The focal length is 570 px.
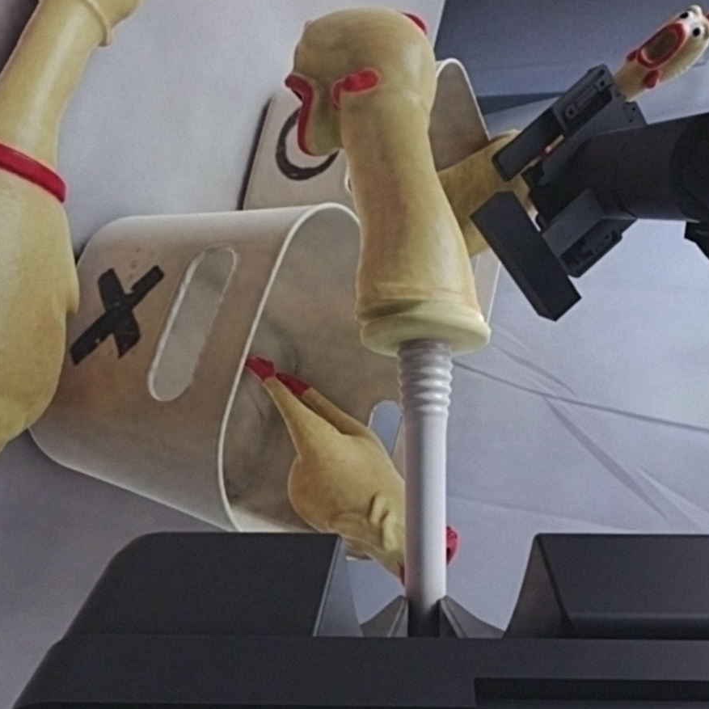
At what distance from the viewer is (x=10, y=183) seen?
25.5 cm

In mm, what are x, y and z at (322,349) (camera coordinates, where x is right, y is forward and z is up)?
(-26, 505, 3)

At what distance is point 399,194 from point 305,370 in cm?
35.9

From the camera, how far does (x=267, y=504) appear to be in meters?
0.47

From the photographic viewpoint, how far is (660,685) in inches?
1.36

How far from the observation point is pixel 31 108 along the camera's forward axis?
267 mm

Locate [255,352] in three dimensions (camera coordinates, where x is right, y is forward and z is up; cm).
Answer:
(-8.0, 48.7, 0.1)

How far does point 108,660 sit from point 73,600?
1.254ft

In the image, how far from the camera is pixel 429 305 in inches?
5.98

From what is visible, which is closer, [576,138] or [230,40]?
[576,138]

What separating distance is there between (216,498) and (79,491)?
155 millimetres

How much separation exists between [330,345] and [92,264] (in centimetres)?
21.3

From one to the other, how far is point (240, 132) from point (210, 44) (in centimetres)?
5.8

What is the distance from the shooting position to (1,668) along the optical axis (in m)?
0.33

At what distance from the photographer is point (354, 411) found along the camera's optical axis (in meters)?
0.49

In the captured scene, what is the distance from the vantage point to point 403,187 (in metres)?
0.17

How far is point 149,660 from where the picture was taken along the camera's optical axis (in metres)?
0.04

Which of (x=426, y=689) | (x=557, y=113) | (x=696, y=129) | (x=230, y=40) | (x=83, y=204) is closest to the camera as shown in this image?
(x=426, y=689)

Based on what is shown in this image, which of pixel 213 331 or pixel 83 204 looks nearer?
pixel 213 331

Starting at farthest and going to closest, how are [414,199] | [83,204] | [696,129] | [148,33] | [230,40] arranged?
[230,40] → [148,33] → [83,204] → [696,129] → [414,199]

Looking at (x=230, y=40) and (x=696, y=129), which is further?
(x=230, y=40)

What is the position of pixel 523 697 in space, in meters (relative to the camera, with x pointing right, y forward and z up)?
(0.011, 0.036, -0.023)

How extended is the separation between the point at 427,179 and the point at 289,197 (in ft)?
0.89
